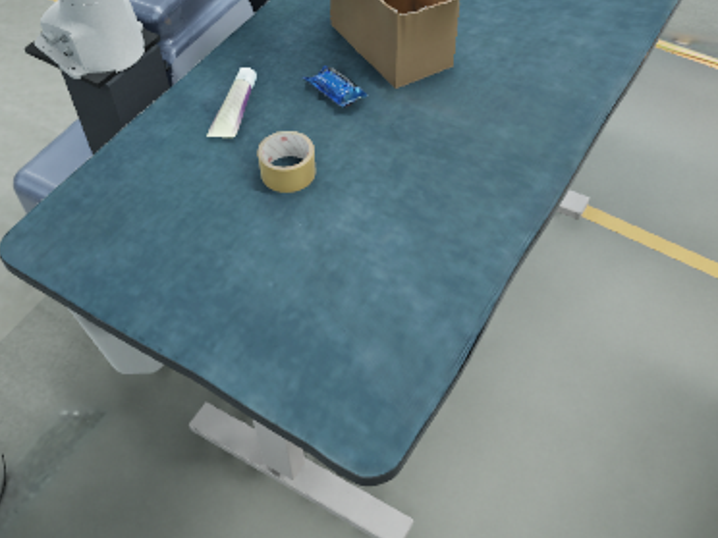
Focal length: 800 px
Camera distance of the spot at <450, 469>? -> 5.9 ft
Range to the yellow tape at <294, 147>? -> 4.3 ft
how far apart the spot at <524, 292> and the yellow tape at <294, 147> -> 3.2 ft
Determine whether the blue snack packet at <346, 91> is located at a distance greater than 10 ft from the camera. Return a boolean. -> False
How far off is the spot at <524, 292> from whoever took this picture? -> 6.8 ft
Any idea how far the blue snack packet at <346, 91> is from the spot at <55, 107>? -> 5.0 ft
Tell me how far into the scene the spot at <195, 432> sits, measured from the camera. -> 6.0 ft
